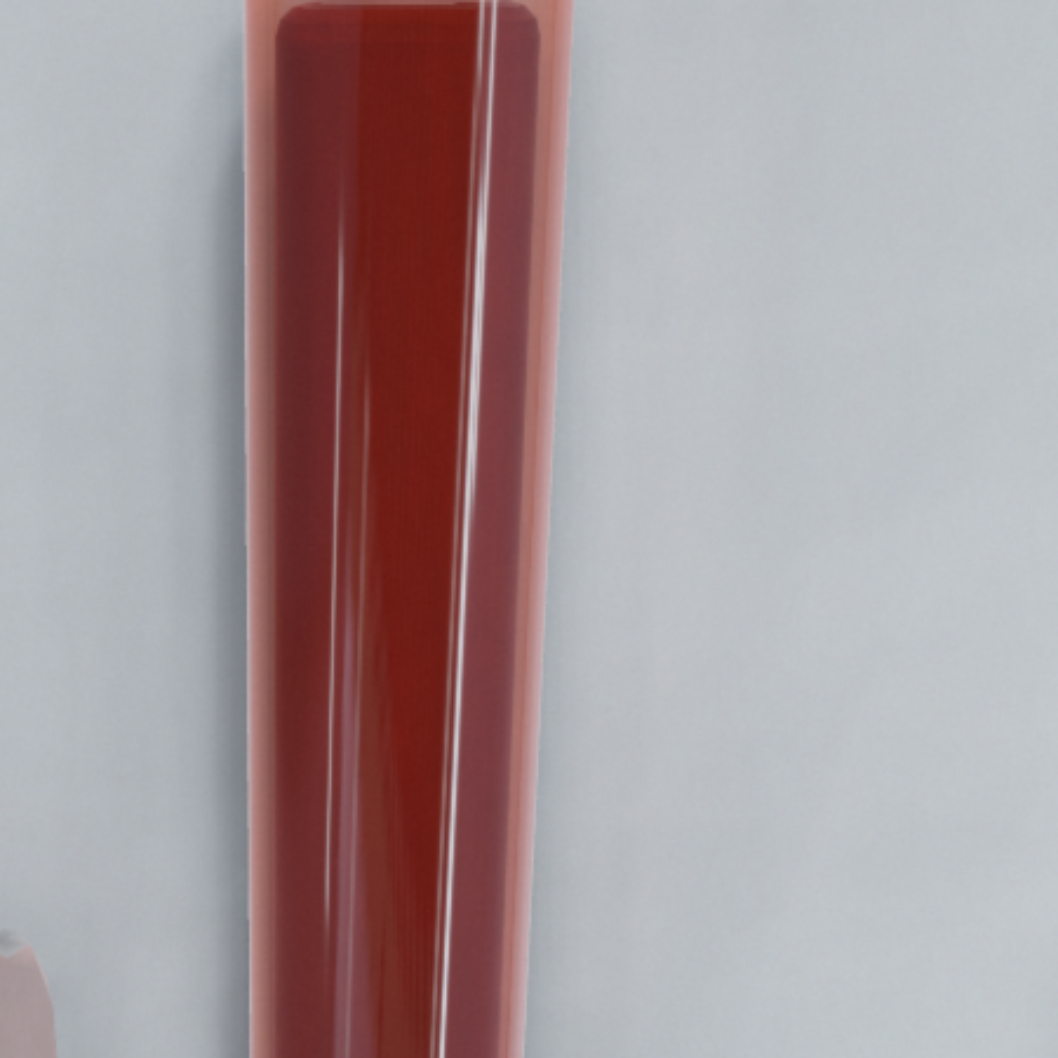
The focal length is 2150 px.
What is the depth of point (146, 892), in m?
0.122
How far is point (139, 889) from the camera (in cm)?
12.2
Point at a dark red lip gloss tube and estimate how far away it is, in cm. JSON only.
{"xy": [351, 224], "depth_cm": 9.4}
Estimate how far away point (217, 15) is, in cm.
10.5
